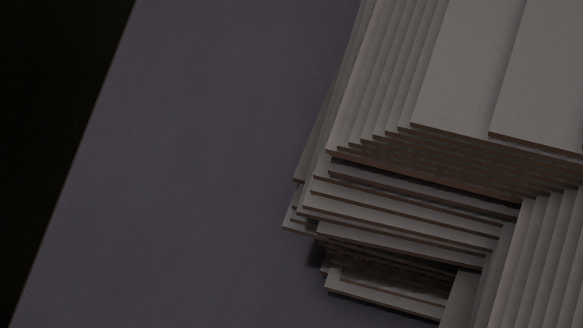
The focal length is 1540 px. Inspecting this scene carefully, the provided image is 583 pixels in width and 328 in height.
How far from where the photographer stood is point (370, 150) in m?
0.246

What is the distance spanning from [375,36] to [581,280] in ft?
0.188

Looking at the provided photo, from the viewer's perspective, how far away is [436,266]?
10.63 inches

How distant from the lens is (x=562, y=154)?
0.755ft

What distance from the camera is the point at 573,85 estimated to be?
23.4 cm

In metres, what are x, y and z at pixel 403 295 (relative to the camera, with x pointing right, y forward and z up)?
(0.022, 0.299, -0.025)

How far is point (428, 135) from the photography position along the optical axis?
237mm

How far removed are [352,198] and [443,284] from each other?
0.150ft

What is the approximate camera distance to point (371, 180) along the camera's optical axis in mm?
255

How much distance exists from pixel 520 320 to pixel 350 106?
0.151 ft

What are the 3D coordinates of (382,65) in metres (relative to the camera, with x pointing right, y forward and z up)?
(0.015, 0.252, 0.016)

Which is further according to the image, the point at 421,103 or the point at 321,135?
the point at 321,135

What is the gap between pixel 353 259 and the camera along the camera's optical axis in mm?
300

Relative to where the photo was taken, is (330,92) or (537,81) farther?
(330,92)

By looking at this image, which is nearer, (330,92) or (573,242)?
(573,242)

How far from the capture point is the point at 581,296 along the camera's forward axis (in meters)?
0.222
